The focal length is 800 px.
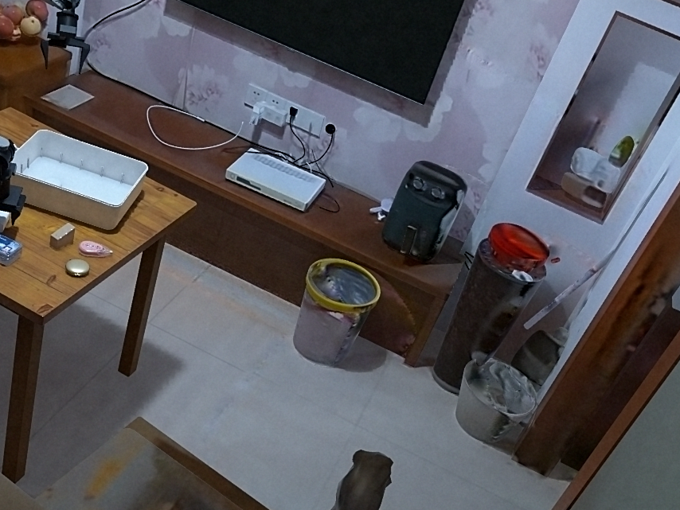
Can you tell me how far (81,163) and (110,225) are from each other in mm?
289

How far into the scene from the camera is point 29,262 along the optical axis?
1.911 m

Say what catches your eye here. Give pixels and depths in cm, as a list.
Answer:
- white storage tray [102,198]: 219.9 cm

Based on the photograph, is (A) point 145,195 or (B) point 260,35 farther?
(B) point 260,35

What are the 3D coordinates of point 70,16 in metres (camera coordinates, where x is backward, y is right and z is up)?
(-2.322, -0.784, 0.694)

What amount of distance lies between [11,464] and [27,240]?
633 mm

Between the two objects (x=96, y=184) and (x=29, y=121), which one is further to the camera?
(x=29, y=121)

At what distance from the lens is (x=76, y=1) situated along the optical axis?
7.618 feet

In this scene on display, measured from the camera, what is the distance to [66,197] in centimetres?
205.2

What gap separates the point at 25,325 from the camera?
6.165ft

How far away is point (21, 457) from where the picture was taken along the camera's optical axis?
2.150 m

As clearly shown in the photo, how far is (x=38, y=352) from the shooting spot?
195.6 cm

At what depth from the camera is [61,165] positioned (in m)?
2.264

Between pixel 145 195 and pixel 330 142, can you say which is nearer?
pixel 145 195

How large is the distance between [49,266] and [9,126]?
25.86 inches

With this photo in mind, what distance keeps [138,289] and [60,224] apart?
43.1cm

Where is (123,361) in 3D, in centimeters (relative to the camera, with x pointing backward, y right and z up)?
(-260.5, -70.6, -34.6)

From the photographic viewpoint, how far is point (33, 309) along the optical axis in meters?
1.792
